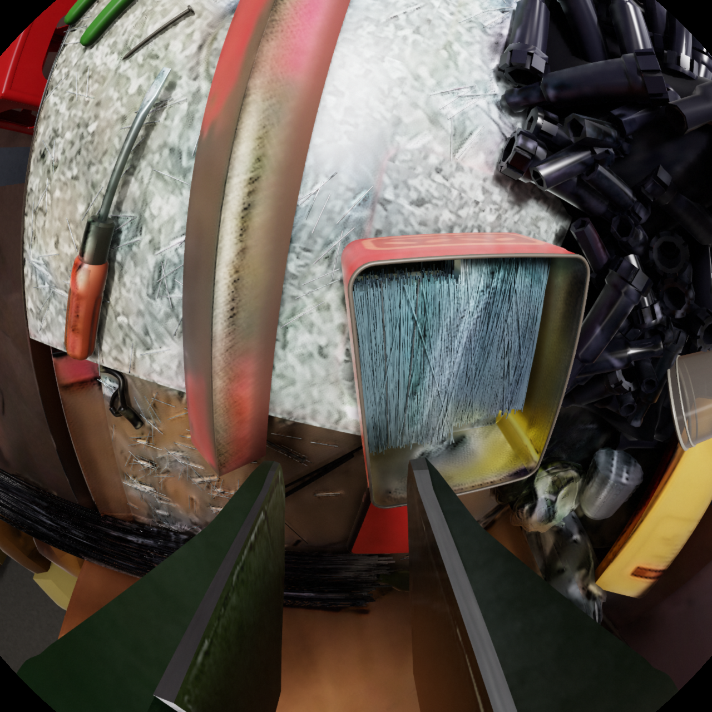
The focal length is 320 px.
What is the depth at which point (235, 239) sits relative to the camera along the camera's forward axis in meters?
0.11

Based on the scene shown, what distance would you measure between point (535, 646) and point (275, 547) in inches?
2.32

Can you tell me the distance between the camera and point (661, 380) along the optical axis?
137 millimetres

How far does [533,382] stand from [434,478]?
0.12 meters

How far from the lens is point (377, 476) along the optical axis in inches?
6.74

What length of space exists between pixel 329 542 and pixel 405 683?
0.24 m

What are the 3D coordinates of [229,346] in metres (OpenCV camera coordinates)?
(-0.057, -0.004, 0.137)

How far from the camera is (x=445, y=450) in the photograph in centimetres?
18.4

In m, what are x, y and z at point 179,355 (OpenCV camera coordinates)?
(-0.097, 0.000, 0.159)

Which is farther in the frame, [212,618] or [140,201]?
[140,201]

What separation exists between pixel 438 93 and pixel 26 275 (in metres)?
0.26

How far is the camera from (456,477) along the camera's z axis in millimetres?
164

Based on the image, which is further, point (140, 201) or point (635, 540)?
point (635, 540)

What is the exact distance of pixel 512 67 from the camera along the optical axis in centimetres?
8.8

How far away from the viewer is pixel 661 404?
0.547 feet

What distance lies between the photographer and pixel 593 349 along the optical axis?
0.13 meters

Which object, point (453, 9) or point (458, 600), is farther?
point (453, 9)
